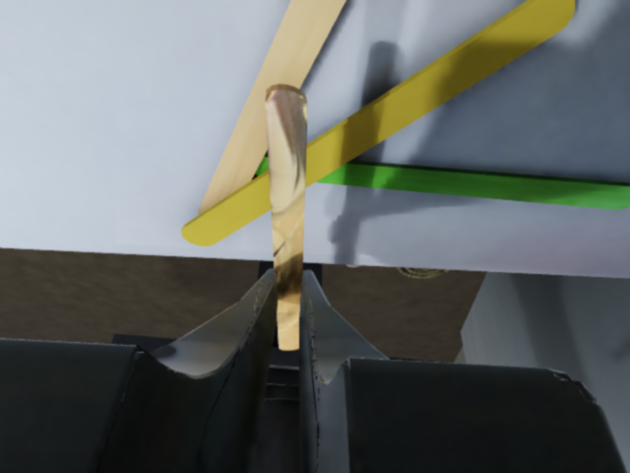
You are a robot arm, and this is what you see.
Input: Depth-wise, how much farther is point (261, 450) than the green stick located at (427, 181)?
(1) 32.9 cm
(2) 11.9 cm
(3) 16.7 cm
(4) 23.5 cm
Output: 2
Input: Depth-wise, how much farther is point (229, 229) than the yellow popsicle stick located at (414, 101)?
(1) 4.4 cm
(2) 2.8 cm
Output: 1
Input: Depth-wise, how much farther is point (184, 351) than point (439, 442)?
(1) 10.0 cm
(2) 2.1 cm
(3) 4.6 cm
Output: 3
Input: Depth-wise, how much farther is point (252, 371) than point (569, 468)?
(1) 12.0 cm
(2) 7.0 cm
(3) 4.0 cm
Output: 2
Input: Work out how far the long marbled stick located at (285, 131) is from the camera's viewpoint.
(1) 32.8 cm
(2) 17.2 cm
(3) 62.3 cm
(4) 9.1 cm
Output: 4
